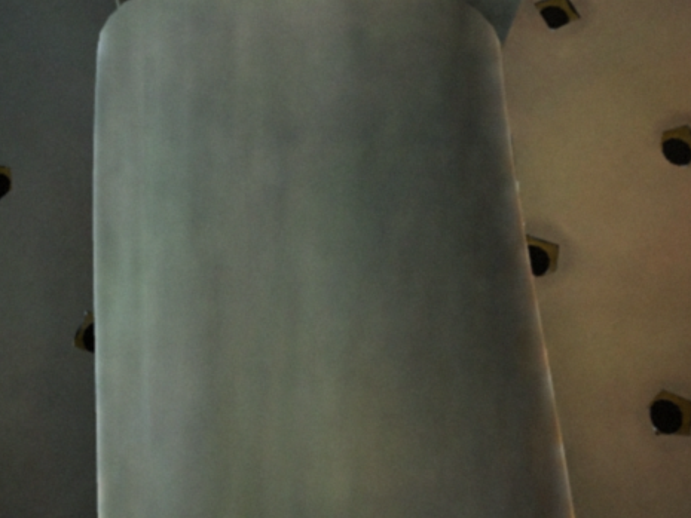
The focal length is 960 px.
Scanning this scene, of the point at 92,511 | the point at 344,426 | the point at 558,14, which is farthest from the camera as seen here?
the point at 558,14

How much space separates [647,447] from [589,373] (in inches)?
0.44

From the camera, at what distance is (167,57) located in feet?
0.21

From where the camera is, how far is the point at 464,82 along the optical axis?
0.211 feet

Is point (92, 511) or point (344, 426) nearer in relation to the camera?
point (344, 426)

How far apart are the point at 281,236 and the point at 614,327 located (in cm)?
7.5

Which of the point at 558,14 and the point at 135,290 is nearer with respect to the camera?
the point at 135,290

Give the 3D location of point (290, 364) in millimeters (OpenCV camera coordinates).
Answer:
(-3, 6, 55)

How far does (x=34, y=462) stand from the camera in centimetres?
11.5

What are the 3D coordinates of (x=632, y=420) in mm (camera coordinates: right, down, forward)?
(35, 20, 119)

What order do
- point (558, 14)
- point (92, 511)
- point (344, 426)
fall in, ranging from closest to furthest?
1. point (344, 426)
2. point (92, 511)
3. point (558, 14)

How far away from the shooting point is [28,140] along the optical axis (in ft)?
0.41

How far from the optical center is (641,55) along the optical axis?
133 millimetres

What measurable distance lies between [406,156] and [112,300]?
0.070 ft

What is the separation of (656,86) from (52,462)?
0.09 m

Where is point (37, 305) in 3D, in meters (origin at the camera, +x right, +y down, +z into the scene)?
(-0.039, 0.006, 0.120)

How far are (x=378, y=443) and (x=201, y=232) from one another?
0.02 metres

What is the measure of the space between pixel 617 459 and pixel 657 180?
37 mm

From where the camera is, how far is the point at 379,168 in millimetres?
59

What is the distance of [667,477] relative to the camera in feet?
0.38

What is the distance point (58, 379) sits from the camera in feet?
0.39

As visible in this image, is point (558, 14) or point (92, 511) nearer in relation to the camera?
point (92, 511)

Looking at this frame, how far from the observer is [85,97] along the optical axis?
5.04 inches
